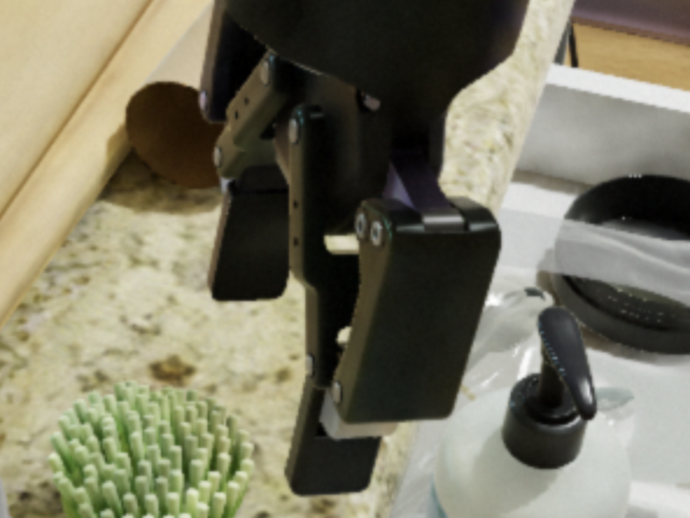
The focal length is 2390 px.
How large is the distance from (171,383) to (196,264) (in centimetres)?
6.4

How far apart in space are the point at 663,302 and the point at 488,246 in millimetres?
536

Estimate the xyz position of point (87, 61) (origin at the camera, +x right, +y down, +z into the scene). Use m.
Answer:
(-0.099, -0.076, 0.913)

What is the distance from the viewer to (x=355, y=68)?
0.543 metres

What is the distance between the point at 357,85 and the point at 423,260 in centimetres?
4.4

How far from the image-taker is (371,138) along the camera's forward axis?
0.553 metres

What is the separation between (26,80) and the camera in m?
0.900

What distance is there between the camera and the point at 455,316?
0.549 m

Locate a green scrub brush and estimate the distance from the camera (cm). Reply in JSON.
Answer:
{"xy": [124, 493], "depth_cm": 74.0}

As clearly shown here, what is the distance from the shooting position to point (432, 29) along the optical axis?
21.19 inches

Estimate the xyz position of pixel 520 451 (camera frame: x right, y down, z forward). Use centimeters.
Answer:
(5.8, 6.4, 79.7)

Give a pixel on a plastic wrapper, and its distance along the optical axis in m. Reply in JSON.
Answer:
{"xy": [546, 246], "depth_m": 1.044}

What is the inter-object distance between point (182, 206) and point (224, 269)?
24.1 centimetres

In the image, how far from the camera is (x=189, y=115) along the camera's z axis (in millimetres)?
936

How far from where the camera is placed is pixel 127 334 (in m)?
0.844

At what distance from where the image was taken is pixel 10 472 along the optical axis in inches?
31.04
